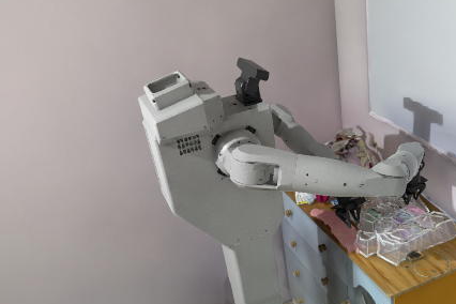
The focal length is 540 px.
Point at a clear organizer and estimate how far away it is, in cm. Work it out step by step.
Location: (404, 243)
Edges: (376, 254), (454, 222)
Size in the image = √((454 - 376)² + (254 - 222)²) = 84 px
Real size ≈ 34.5 cm
Distance = focal length × real size / size in the image = 540 × 34.5 / 84 = 221.8 cm
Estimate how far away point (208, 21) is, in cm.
237.4
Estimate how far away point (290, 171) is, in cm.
159.8
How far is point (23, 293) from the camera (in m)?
2.573
